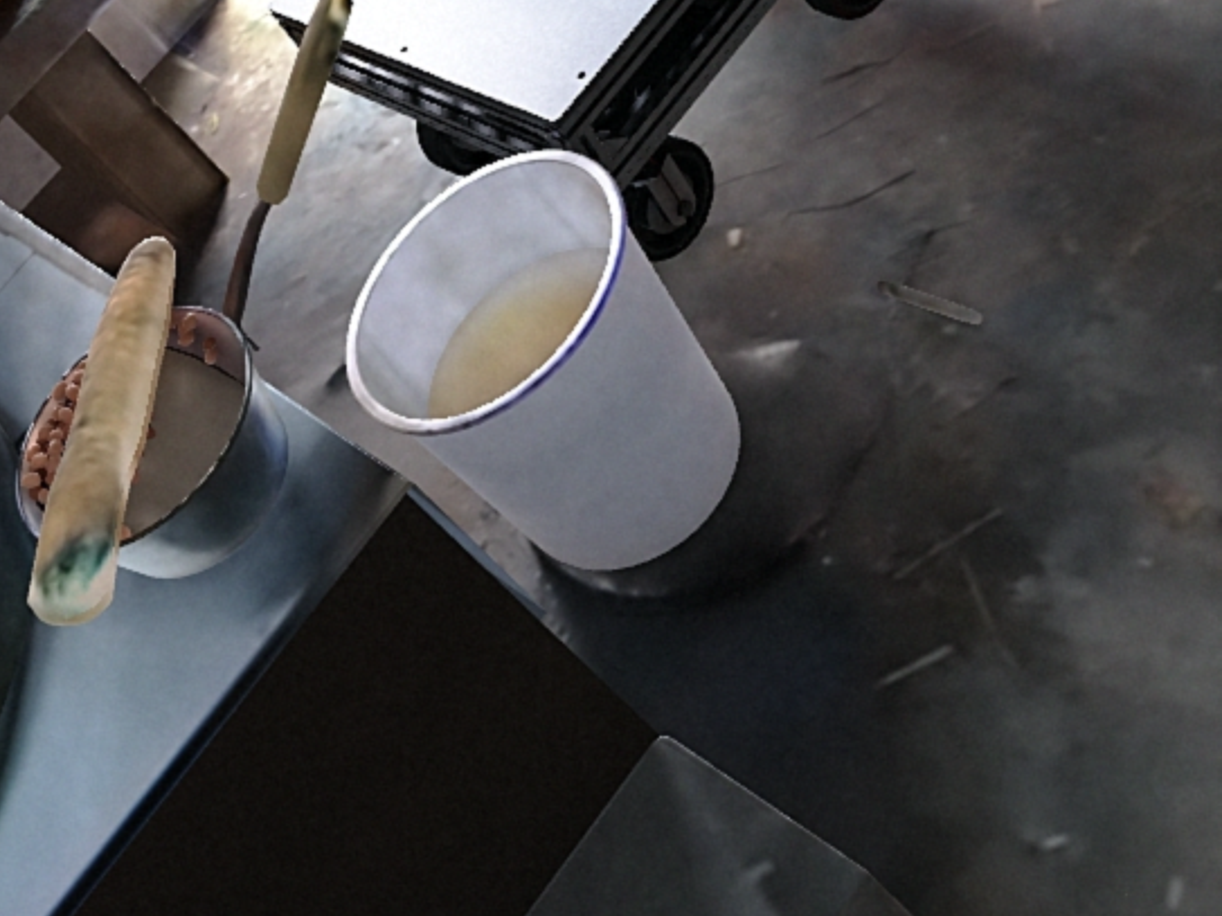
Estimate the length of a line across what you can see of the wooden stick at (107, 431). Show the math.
True span ~ 4.4 cm
Edge pixels: (72, 424), (146, 439)
Apparent span = sqrt((146 - 72)**2 + (439 - 424)**2) = 76 px
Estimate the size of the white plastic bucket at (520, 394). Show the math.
True span ~ 42.9 cm
Edge pixels: (436, 198), (632, 564)
Apparent span = sqrt((632 - 436)**2 + (564 - 198)**2) = 415 px
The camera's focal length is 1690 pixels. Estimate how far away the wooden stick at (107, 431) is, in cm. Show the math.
Distance from the camera = focal length * true span / apparent span = 1690 * 4.4 / 76 = 97.8 cm
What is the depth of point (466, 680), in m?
1.06
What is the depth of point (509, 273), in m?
1.82
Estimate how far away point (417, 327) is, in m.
1.77
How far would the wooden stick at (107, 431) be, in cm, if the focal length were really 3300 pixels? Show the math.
Distance from the camera = focal length * true span / apparent span = 3300 * 4.4 / 76 = 191.1 cm
